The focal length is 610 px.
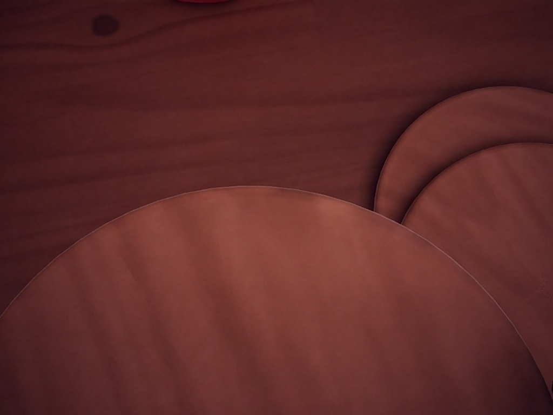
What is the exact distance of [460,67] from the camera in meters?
0.201

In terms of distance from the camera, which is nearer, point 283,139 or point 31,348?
point 31,348

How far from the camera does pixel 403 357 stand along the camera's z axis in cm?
8.6

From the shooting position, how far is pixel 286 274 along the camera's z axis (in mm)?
89

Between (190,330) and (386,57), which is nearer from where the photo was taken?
(190,330)

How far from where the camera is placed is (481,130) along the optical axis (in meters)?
0.189

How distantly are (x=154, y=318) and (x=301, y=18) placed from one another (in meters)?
0.145

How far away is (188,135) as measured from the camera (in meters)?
0.194

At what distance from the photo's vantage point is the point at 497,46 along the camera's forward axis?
20.3 centimetres

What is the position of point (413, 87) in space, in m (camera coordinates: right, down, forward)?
(0.045, -0.040, 0.199)

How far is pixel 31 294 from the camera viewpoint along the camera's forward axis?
0.088m

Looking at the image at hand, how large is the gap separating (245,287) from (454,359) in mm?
31

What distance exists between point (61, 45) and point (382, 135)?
111 mm

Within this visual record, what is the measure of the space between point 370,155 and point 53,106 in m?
0.104

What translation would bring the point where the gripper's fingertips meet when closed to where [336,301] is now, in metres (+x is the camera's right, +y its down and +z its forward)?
(0.012, -0.010, 0.000)

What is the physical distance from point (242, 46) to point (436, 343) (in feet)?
0.465

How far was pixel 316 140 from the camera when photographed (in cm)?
19.4

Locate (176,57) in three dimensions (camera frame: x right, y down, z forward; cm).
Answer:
(-3.3, -5.0, 20.1)

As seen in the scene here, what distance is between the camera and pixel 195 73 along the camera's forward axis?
0.200 metres

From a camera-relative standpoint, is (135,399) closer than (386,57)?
Yes

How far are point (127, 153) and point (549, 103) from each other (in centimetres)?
13.5

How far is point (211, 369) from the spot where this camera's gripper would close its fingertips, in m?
0.006

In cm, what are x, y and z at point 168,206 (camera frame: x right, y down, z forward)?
(-1.6, 0.0, 9.1)

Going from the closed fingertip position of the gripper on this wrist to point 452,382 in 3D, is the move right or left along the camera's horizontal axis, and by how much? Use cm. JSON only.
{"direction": "right", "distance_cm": 2.8}
